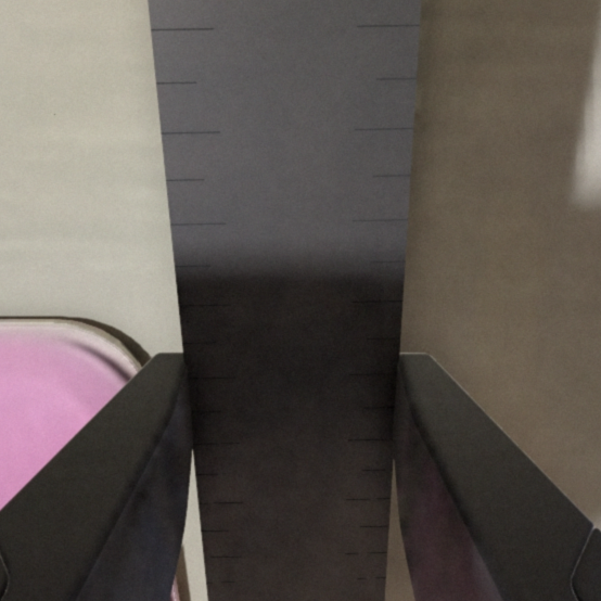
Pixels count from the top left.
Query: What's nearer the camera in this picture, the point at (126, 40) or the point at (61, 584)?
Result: The point at (61, 584) is nearer.
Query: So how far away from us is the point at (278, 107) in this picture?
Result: The depth is 7.9 cm.
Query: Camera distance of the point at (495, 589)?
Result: Around 6.2 cm.
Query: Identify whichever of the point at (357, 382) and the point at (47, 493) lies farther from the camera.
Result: The point at (357, 382) is deeper.
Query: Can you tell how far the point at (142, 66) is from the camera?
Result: Around 10.9 cm.
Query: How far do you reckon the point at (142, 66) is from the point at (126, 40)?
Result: I'd say 0.4 cm.
